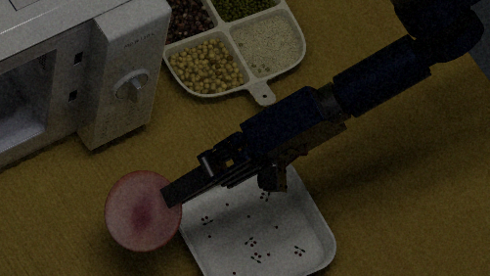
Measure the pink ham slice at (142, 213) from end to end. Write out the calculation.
Real size ≈ 8.5 cm
Opposite edges: (142, 170), (142, 252)
Apparent size = 252 - 170 = 82 px
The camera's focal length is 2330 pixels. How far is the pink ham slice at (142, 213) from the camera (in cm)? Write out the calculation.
Distance = focal length · real size / apparent size = 2330 · 8.5 / 82 = 241.5 cm
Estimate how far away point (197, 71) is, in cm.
261.8
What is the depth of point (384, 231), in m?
2.55
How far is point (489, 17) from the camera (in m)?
3.56
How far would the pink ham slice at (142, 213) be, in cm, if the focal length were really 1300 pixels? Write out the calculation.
Distance = focal length · real size / apparent size = 1300 · 8.5 / 82 = 134.8 cm
